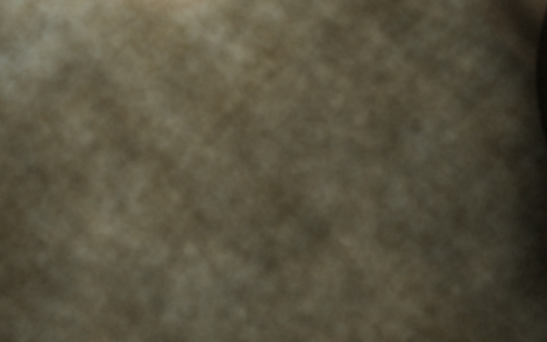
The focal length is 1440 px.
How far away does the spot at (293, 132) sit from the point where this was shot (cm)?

Somewhere near 29 centimeters.

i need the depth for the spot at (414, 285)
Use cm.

Roughly 28 centimeters.

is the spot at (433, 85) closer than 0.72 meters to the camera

yes

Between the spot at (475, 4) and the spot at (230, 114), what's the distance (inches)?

My estimate is 2 inches.

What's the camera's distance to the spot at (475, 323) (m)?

I'd say 0.28 meters.

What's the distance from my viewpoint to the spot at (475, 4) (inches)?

Estimated at 12 inches.

